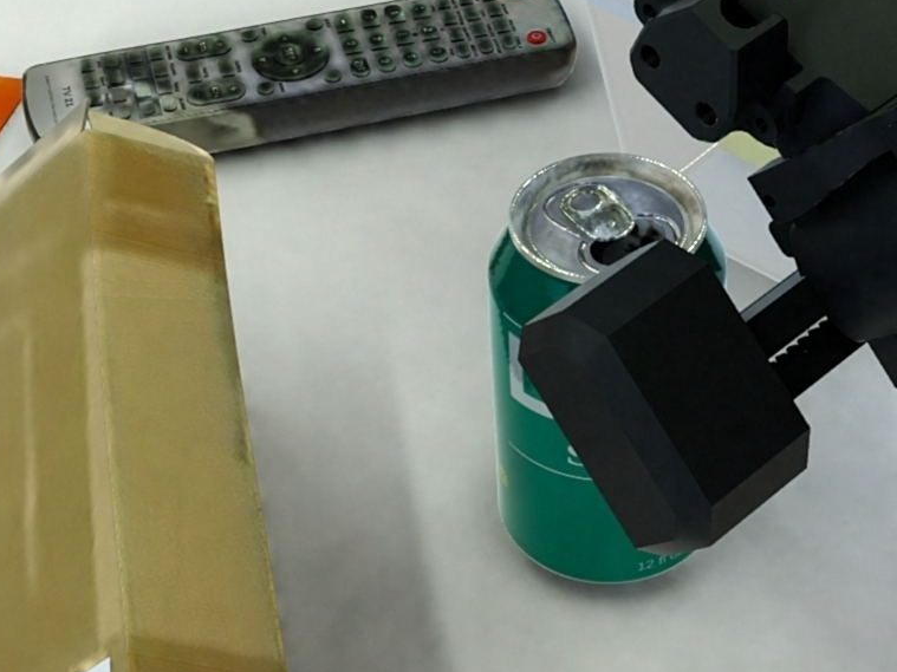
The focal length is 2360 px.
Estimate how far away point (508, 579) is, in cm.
70.6
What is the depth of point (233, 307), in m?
0.807
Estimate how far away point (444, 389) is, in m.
0.769
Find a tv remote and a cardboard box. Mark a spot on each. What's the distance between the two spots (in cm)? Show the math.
Tv remote: at (248, 103), depth ≈ 85.5 cm
Cardboard box: at (12, 605), depth ≈ 58.8 cm
Difference in the image plane ≈ 15.8 cm
Depth difference = 85.5 - 58.8 = 26.7 cm
Straight-line distance = sqrt(difference in the image plane^2 + depth difference^2) = sqrt(15.8^2 + 26.7^2) = 31.0 cm
